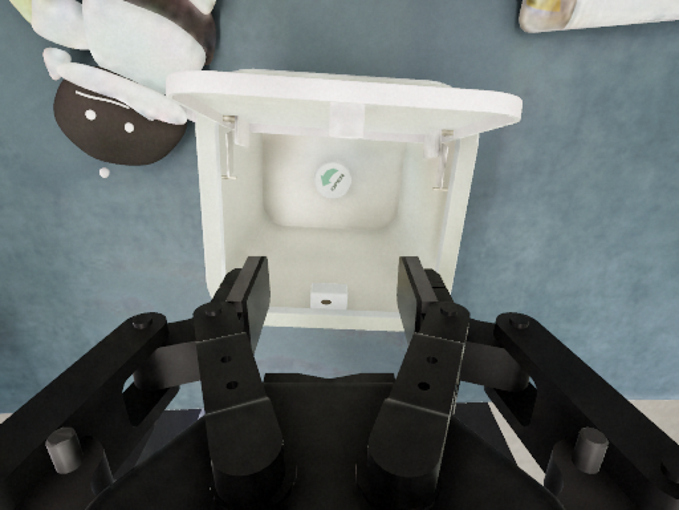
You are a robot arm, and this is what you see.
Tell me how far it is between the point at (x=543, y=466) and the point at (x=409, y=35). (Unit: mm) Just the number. 323
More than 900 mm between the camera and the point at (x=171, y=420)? no
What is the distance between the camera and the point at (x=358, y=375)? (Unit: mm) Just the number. 100
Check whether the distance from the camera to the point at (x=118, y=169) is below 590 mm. yes
